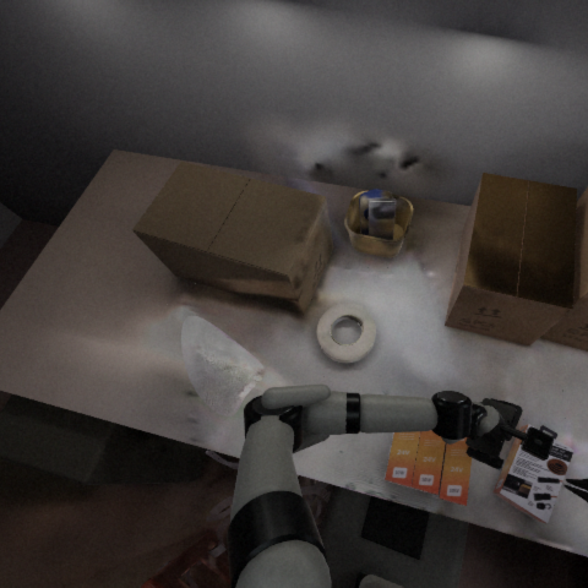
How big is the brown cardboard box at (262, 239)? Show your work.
True size ≈ 47.8 cm
Edge pixels: (149, 205), (328, 260)
Size in pixels = sqrt((328 - 149)^2 + (260 - 205)^2) = 187 px
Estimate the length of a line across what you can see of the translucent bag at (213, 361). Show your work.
True size ≈ 15.3 cm
Edge pixels: (193, 387), (231, 339)
Size in pixels = sqrt((231 - 193)^2 + (387 - 339)^2) = 61 px
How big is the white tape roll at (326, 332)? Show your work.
True size ≈ 16.4 cm
Edge pixels: (346, 302), (346, 362)
Size in pixels = 362 - 302 = 60 px
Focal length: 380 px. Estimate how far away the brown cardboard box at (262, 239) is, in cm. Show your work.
Depth = focal length * true size / size in pixels = 380 * 47.8 / 187 = 97.1 cm
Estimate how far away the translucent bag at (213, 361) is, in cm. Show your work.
Depth = focal length * true size / size in pixels = 380 * 15.3 / 61 = 95.3 cm
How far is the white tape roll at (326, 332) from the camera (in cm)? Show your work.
Depth = focal length * true size / size in pixels = 380 * 16.4 / 60 = 103.9 cm
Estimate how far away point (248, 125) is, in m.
1.139
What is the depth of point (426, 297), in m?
1.069
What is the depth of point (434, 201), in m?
1.217
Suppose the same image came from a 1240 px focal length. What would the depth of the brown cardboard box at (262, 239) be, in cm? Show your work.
Depth = focal length * true size / size in pixels = 1240 * 47.8 / 187 = 317.0 cm
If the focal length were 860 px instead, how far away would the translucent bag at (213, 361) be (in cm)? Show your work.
Depth = focal length * true size / size in pixels = 860 * 15.3 / 61 = 215.7 cm
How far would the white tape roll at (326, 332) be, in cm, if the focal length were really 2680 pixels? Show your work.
Depth = focal length * true size / size in pixels = 2680 * 16.4 / 60 = 732.5 cm
